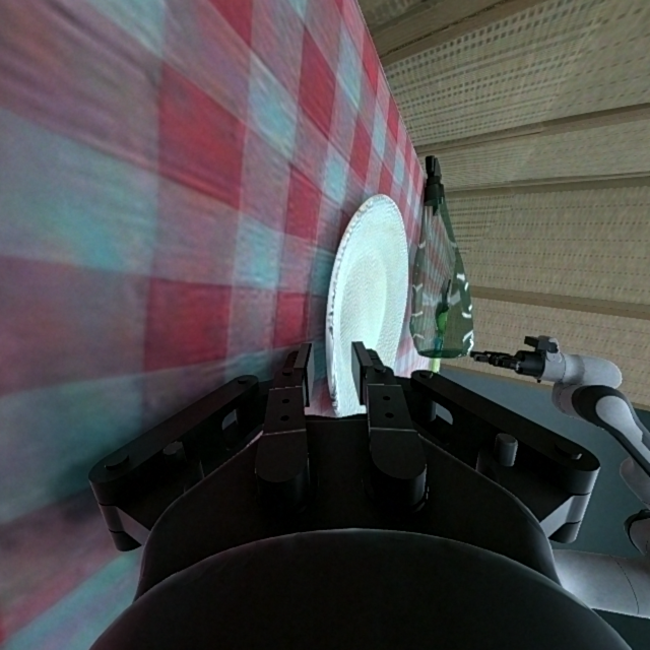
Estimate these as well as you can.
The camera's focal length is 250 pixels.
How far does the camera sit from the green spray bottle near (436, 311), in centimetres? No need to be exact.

37cm

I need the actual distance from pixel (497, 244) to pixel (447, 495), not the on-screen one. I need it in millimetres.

1456mm

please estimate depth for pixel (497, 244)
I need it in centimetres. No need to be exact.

120cm

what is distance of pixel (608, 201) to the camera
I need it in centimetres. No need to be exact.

97cm

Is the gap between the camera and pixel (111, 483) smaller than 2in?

no

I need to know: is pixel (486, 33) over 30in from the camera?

no

